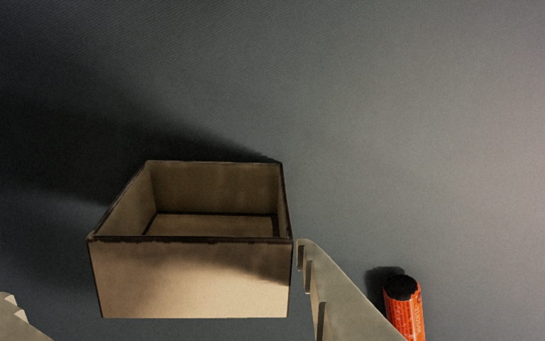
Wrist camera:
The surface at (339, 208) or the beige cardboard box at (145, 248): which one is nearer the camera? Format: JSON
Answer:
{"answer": "beige cardboard box at (145, 248)"}
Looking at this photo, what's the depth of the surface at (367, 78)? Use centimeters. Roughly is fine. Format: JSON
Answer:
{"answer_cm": 16}
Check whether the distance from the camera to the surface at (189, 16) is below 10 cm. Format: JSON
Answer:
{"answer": false}
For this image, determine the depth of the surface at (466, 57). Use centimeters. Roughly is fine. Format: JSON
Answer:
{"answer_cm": 16}
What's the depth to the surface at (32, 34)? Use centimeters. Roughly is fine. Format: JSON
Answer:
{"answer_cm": 15}
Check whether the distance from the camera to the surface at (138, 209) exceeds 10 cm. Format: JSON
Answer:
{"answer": true}
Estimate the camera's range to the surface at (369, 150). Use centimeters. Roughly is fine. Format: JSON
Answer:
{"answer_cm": 17}
